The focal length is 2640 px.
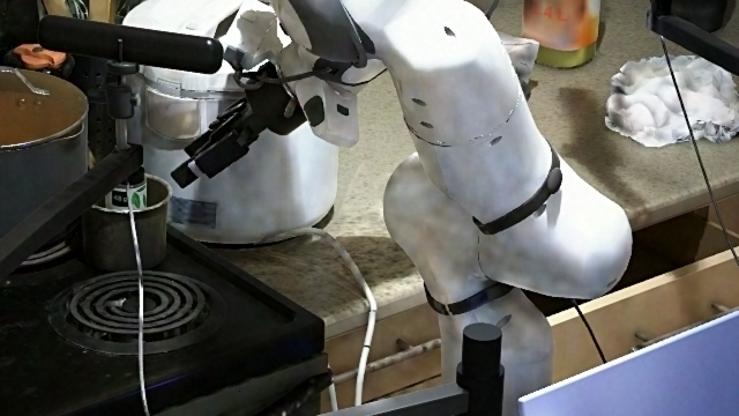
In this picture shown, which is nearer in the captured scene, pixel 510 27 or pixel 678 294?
pixel 678 294

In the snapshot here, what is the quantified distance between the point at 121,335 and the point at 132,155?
54.3 centimetres

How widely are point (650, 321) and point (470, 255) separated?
2.218 ft

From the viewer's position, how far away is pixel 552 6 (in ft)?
11.815

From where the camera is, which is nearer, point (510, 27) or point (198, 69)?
point (198, 69)

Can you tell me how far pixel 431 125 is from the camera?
236.6 centimetres

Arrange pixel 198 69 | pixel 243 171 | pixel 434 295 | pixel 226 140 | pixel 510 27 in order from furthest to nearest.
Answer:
1. pixel 510 27
2. pixel 243 171
3. pixel 226 140
4. pixel 434 295
5. pixel 198 69

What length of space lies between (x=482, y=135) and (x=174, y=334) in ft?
2.085

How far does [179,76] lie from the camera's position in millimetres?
2995

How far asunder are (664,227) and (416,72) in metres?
1.152

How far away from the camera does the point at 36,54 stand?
308.0 cm

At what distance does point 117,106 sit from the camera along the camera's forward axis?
240.0 cm

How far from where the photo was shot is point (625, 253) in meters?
2.495

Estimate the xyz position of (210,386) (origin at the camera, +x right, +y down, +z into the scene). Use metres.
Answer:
(-0.166, 0.186, 2.759)

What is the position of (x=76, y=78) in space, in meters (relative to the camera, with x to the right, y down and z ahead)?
(-0.355, -0.157, 3.199)

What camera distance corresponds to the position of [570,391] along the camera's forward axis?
7.427 feet

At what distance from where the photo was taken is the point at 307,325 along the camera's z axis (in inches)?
111.34
